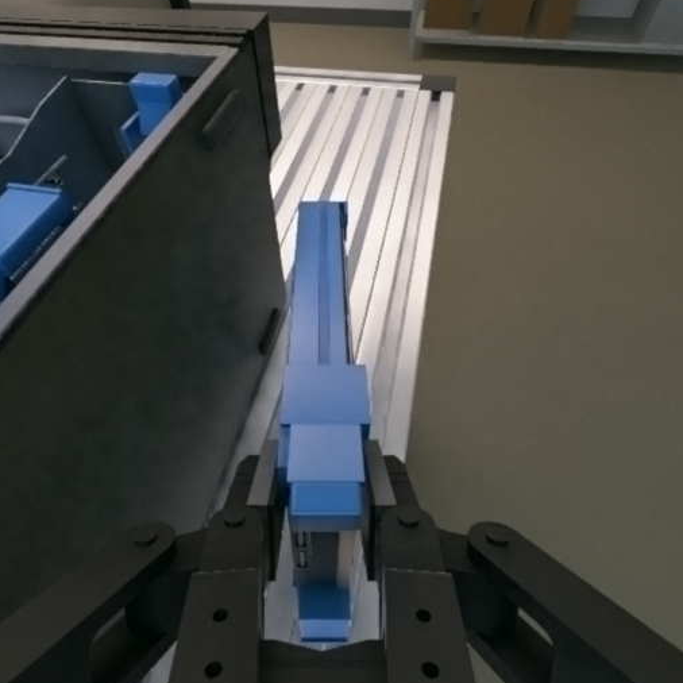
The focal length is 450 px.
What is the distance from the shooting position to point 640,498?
106.0 centimetres

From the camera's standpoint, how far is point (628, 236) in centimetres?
157.2

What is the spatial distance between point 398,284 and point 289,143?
21.0 cm

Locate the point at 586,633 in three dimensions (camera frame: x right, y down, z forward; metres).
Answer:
(0.040, 0.048, 0.079)

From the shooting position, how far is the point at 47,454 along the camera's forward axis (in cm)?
11.4

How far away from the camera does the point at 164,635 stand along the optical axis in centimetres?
9.7

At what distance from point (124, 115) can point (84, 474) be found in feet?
0.496

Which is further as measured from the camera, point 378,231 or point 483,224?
point 483,224

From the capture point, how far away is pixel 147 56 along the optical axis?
0.182m

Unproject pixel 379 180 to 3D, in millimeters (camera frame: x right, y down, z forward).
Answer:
(34, -151, 414)

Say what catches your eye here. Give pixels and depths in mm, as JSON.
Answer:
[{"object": "drive caddy", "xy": [330, 506], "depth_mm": 106}]

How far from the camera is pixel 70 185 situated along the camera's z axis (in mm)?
191

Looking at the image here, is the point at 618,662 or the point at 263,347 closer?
the point at 618,662

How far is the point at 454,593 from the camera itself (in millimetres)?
79

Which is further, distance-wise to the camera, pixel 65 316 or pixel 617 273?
pixel 617 273

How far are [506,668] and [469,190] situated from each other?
71.63 inches

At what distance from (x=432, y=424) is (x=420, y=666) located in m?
1.131

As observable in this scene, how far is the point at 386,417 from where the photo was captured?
0.892ft
